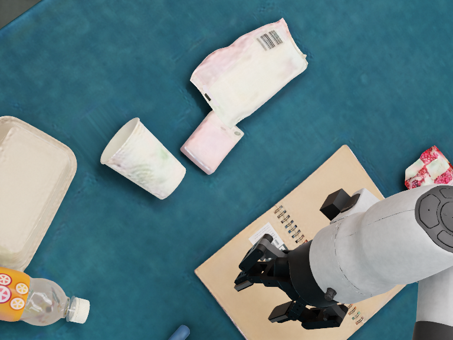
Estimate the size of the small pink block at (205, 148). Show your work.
Actual span ~ 6.7 cm
Edges: (194, 163), (225, 125)
Span in the image = sqrt((225 - 194)**2 + (163 - 125)**2) = 49 px
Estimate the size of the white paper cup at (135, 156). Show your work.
Actual span ~ 11.1 cm
Edges: (114, 135), (171, 192)
Span in the image = sqrt((171 - 114)**2 + (192 - 135)**2) = 81 px
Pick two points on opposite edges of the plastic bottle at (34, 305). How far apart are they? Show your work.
Actual span ~ 5.6 cm
Edges: (32, 324), (39, 278)
Span in the image = sqrt((39 - 32)**2 + (324 - 278)**2) = 47 px
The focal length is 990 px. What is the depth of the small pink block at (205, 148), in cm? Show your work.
Distance = focal length * actual span / span in the image = 990 * 6.7 / 49 = 135.4 cm
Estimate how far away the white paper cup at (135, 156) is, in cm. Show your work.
Distance = focal length * actual span / span in the image = 990 * 11.1 / 81 = 135.7 cm
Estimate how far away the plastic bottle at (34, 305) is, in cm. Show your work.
Distance = focal length * actual span / span in the image = 990 * 5.6 / 47 = 118.0 cm
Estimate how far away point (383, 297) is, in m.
1.414
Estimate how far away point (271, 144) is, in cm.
139.2
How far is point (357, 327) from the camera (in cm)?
138.8
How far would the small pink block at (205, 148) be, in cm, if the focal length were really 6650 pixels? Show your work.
Distance = focal length * actual span / span in the image = 6650 * 6.7 / 49 = 909.3 cm
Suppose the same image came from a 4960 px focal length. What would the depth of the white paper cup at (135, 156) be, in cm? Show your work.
Distance = focal length * actual span / span in the image = 4960 * 11.1 / 81 = 679.7 cm
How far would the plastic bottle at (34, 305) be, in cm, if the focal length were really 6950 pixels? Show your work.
Distance = focal length * actual span / span in the image = 6950 * 5.6 / 47 = 828.1 cm
